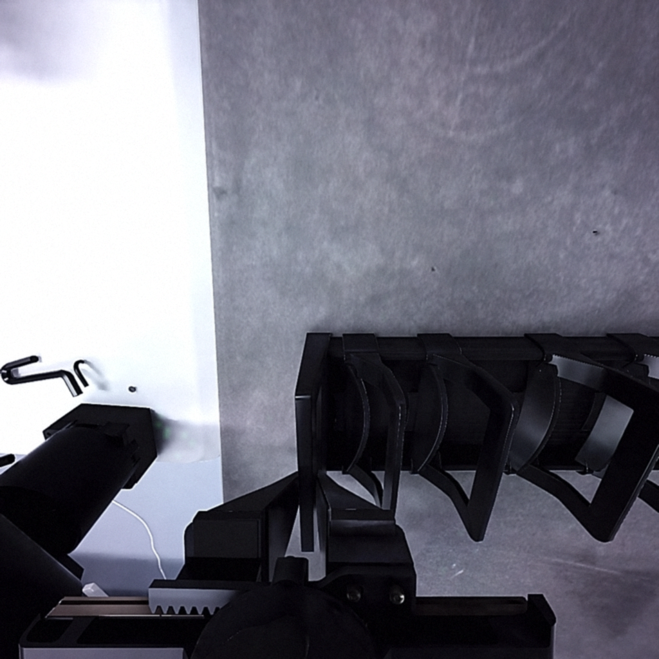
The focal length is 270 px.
Could you work out the distance between the black dish rack located at (x=403, y=425) and point (x=52, y=238)?
24.6 cm.
Camera distance of the black dish rack located at (x=403, y=425)?
13.5 cm.
How far back from the lens is point (x=65, y=433)?
18.5 cm.
What distance is point (x=551, y=87) from the camera at?
15.2 cm.
